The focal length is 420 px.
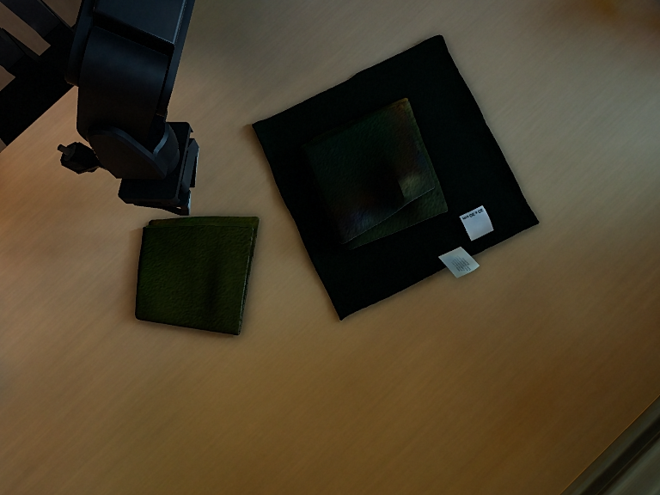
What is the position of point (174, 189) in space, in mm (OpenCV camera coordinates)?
(-171, -64, 464)

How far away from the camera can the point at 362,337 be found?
584mm

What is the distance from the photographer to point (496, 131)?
60.7 cm

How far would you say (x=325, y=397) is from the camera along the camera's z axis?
0.578 metres

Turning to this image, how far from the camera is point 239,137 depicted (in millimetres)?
631

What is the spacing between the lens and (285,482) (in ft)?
1.864

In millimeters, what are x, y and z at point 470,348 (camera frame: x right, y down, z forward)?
(190, 137, 573)

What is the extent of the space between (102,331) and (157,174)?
0.986 ft

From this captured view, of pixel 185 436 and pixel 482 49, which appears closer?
pixel 185 436

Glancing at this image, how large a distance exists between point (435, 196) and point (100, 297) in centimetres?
49.9

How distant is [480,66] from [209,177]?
16.94 inches

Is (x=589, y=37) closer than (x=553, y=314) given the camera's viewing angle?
No

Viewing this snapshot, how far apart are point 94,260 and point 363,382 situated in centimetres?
42.7

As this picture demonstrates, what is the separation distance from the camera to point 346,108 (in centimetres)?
62.0

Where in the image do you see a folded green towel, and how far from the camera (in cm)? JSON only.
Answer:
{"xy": [197, 267], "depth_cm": 59.6}

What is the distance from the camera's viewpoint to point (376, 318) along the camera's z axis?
58.6 centimetres

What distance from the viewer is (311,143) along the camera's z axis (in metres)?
0.599
